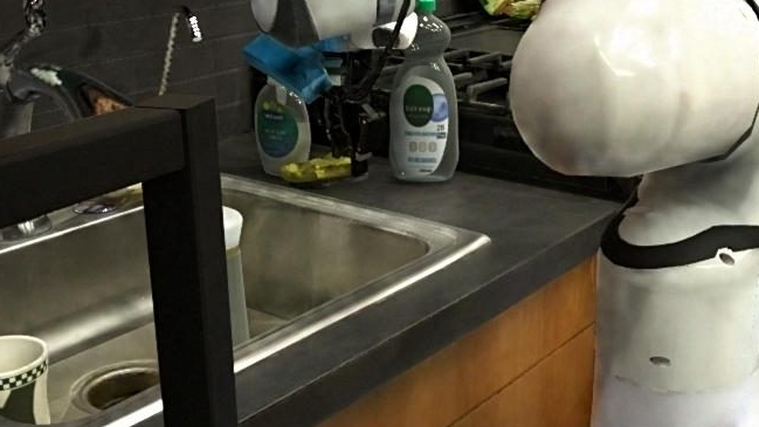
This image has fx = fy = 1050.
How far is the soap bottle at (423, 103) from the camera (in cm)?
127.0
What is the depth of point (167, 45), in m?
1.198
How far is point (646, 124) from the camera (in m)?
0.573
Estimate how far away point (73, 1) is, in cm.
127.9
